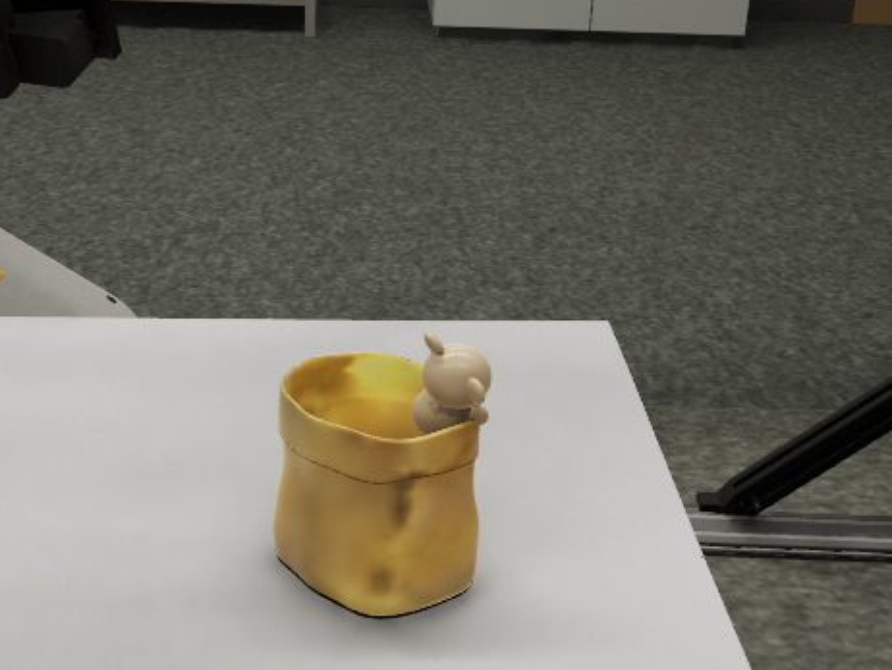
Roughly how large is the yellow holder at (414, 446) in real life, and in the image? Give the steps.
Actual size ≈ 11.0 cm
Opposite edges: (366, 617), (388, 353)
Size in the image = sqrt((388 - 366)^2 + (617 - 353)^2) = 265 px
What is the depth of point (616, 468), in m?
0.681
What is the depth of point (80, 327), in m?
0.815
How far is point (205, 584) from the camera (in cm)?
58.4
